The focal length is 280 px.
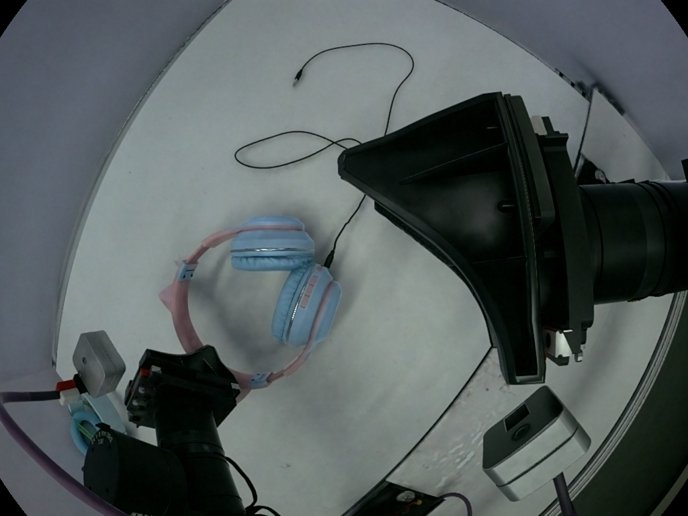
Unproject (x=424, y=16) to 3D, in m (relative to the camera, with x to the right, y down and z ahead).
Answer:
(0.139, -0.414, 0.343)

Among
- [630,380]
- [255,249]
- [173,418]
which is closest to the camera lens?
[173,418]

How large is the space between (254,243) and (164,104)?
0.363 m

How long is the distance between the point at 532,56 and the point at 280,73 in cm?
44.3

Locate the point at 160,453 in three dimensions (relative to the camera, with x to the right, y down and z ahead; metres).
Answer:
(-0.113, 0.121, 0.117)

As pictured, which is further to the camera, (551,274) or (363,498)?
(363,498)

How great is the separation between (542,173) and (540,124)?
2.6 centimetres

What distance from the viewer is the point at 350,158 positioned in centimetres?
12.9

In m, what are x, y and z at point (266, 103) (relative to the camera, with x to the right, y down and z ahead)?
(-0.113, -0.225, 0.358)

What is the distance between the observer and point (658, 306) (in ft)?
1.021

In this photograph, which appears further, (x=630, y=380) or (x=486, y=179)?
(x=630, y=380)

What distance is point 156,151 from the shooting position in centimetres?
36.9

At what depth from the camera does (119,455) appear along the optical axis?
88mm

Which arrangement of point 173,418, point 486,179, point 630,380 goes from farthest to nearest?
point 630,380 → point 173,418 → point 486,179

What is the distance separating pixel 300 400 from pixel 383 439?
13.6 centimetres

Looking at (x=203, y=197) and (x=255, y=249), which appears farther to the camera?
(x=203, y=197)

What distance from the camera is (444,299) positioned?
34.4 centimetres

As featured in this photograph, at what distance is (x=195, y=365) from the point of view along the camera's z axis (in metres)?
0.252

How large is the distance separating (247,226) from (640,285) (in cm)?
29.4

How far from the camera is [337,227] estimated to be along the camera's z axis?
35.2 centimetres

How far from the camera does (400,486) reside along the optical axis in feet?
1.116

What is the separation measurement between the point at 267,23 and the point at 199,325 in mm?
512

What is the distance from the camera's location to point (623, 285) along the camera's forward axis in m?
0.074
